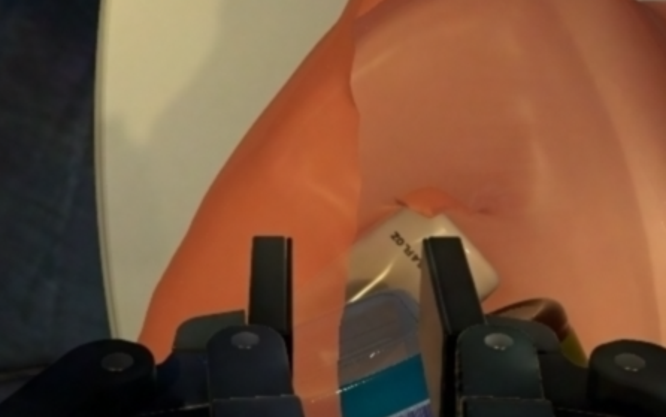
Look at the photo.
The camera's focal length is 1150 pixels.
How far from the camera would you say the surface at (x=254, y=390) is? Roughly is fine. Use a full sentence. The camera's distance to the surface at (x=254, y=390) comes out to 16 centimetres.
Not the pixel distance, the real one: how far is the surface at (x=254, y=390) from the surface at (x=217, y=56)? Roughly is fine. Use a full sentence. The distance of the surface at (x=254, y=390) from the surface at (x=217, y=56) is about 26 centimetres.
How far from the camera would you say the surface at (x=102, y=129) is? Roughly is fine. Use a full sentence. Relative to the camera, the surface at (x=102, y=129) sits at a depth of 41 centimetres.
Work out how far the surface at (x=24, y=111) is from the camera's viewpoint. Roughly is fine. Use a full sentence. The z-distance from the camera to the surface at (x=24, y=111) is 147 centimetres.
